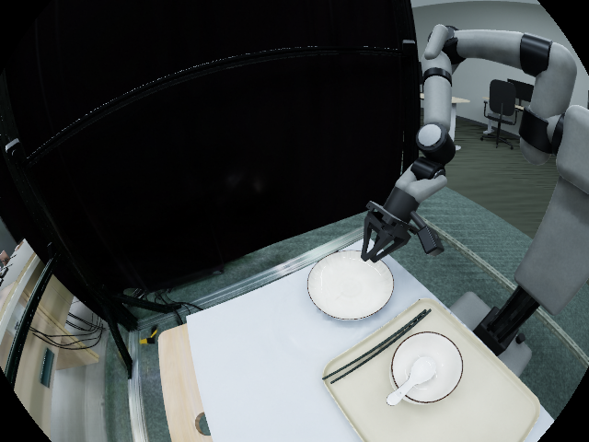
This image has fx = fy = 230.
Figure out whether the white ceramic spoon at (420, 366) or point (461, 232) is nearer the camera.
=> The white ceramic spoon at (420, 366)
How far into the scene is the white plate at (346, 292), counting from the camera (centimeters)?
=> Around 44.8 cm
Report the point-to-point distance between the white plate at (346, 292) and the white ceramic spoon at (420, 366). Answer in centimeters.
=> Around 21.7 cm
Is point (113, 207) at a shallower depth than point (80, 141)?
=> No
how about point (454, 249), is it farther than 50 cm from the camera
=> Yes
Which is at less depth: point (229, 321) or point (453, 215)?
=> Point (229, 321)
For this image, determine the depth of point (353, 431). Answer in centimeters.
=> Around 22.9 cm
